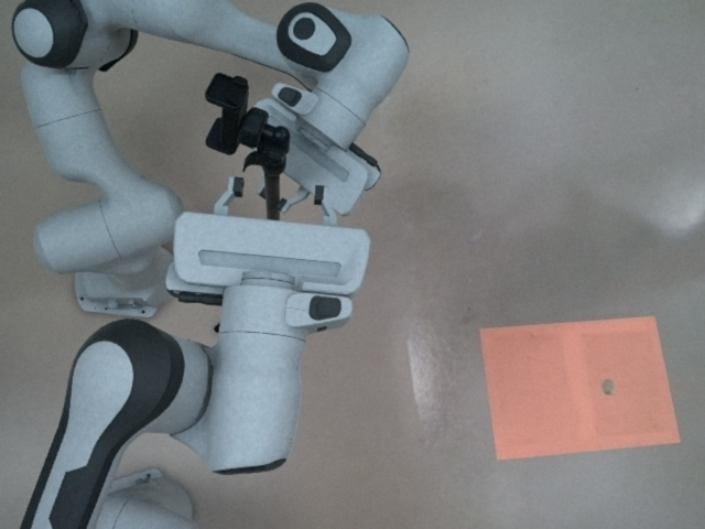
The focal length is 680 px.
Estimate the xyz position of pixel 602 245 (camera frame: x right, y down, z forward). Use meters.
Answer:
(0.599, -0.046, 1.643)

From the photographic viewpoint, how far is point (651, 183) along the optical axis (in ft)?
5.579

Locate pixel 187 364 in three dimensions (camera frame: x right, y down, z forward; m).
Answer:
(-0.153, 0.093, 0.636)

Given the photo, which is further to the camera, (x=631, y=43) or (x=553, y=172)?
(x=631, y=43)

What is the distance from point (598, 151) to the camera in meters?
1.709

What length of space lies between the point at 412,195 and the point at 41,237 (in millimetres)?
833

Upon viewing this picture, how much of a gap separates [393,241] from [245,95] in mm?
875

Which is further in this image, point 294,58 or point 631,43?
point 631,43

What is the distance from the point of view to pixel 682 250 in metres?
1.660

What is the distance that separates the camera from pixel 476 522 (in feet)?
4.742

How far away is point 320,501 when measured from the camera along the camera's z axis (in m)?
1.425

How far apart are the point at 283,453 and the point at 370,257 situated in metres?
0.958

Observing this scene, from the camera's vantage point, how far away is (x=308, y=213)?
159.0cm

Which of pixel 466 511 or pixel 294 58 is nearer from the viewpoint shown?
pixel 294 58

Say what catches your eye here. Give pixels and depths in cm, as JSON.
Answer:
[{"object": "black stand", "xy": [235, 98], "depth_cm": 74.9}]

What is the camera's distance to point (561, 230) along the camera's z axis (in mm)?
1642

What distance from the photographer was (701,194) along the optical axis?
170.6 centimetres

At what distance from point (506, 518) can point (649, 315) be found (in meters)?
0.580
